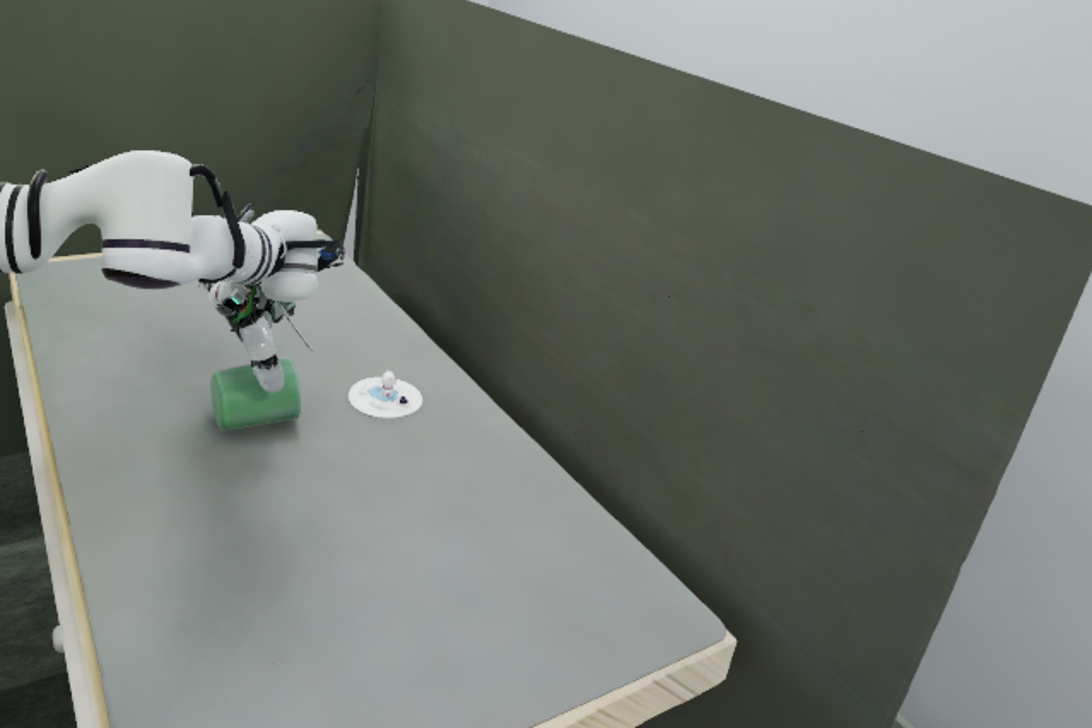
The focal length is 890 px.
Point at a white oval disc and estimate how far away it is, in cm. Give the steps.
Pixel: (373, 393)
Opposite edges: (349, 394), (420, 394)
Apparent size = 420 − 349 = 71 px
Physical size ≈ 10.5 cm
Depth = focal length × physical size ÷ apparent size = 890 × 10.5 ÷ 71 = 131.6 cm
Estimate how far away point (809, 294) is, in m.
1.032
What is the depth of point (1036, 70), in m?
1.406
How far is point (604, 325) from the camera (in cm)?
138.2
